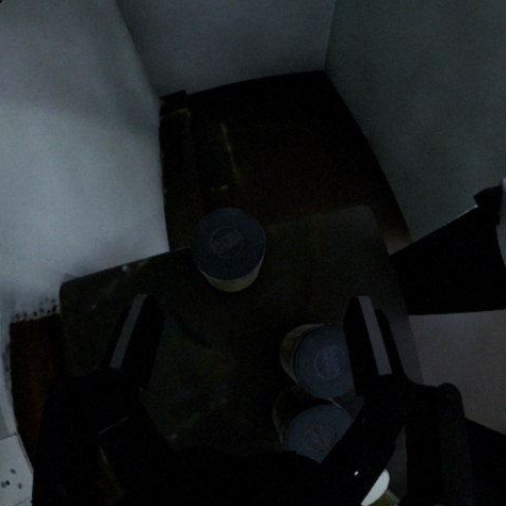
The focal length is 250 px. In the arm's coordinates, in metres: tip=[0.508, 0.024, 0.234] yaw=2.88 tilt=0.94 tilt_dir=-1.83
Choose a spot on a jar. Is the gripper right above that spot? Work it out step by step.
Jar: at (288, 355)
Where the gripper would land: (264, 309)
Error right in the picture ≈ 0.031 m
Error up in the picture ≈ -0.059 m
Picture right, in the arm's axes = (cos(yaw), sin(yaw)) = (cos(2.88), sin(2.88)) = (-0.966, 0.259)
Picture up, in the arm's axes = (-sin(yaw), cos(yaw)) = (-0.259, -0.966)
Move = error right × picture right + error up × picture up = 0.031 × (-0.966, 0.259) + (-0.059) × (-0.259, -0.966) = (-0.015, 0.065) m
Target = tip + move = (0.508, 0.024) + (-0.015, 0.065) = (0.493, 0.089) m
Distance to move = √((-0.015)² + 0.065²) = 0.067 m
Lined up (within 0.02 m)? 0.067 ≥ 0.02, so no
